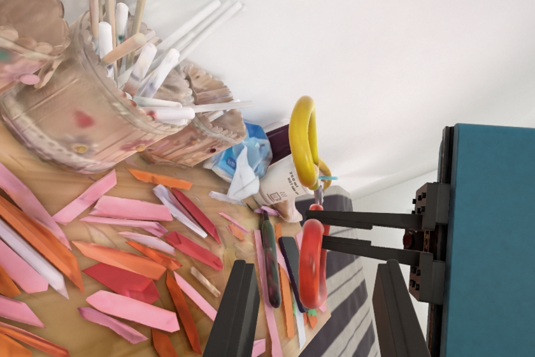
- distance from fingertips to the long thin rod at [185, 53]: 29.0 centimetres
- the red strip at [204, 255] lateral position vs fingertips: left by 14.1 centimetres
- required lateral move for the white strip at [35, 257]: left
